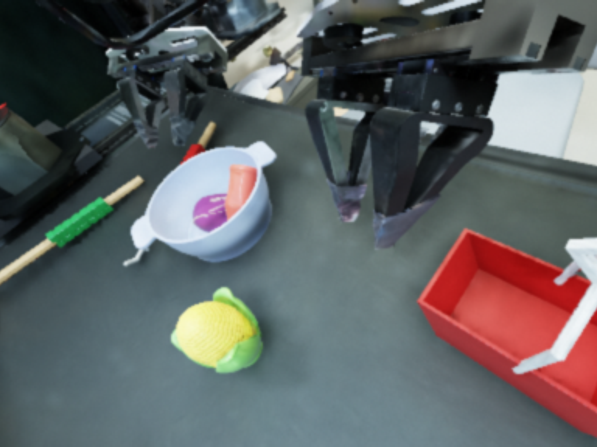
> What's the z-distance of the light blue bowl at pixel (176,227) from the camera? I need it in cm.
Estimated at 30 cm.
> Find the distance between the toy corn leaf at pixel (246,349) and the light blue bowl at pixel (176,227). I need it in cm.
18 cm
> How far does the spot at (409,387) lie from the point of view of this shot? I need it in cm.
The spot at (409,387) sits about 17 cm away.
> What is the depth value of the bucket at pixel (590,382)? I need it in cm.
About 15 cm from the camera.
> What's the distance from my viewpoint to the spot at (3,253)? I need it in cm.
40 cm.
